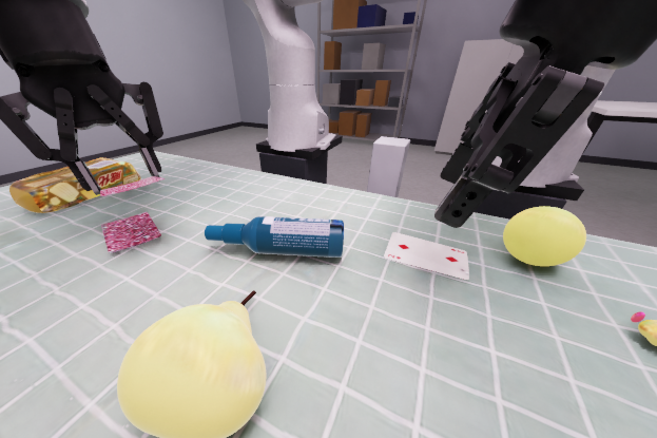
In this picture, how far from the camera is the yellow ball @ column 554, row 228 in cm?
The camera is separated from the yellow ball @ column 554, row 228 by 22.6 cm.
How far should the jaws open to grab the blue bottle @ column 270, row 230 in cm?
The blue bottle @ column 270, row 230 is roughly 4.0 cm across.
Determine the length of the blue bottle @ column 270, row 230. I need it in cm.
The object referred to as the blue bottle @ column 270, row 230 is roughly 13.4 cm long.
